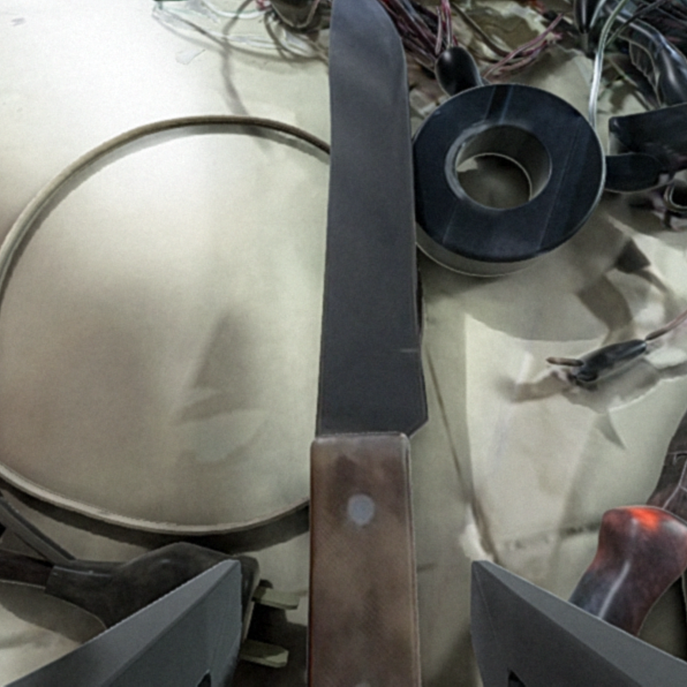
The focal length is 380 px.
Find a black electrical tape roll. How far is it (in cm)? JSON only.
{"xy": [540, 121], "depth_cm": 14.0}
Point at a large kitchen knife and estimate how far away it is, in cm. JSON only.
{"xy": [375, 522], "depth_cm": 9.3}
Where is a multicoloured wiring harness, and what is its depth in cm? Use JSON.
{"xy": [641, 143], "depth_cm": 14.6}
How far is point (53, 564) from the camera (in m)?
0.098
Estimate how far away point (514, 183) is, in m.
0.164
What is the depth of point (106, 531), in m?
0.113
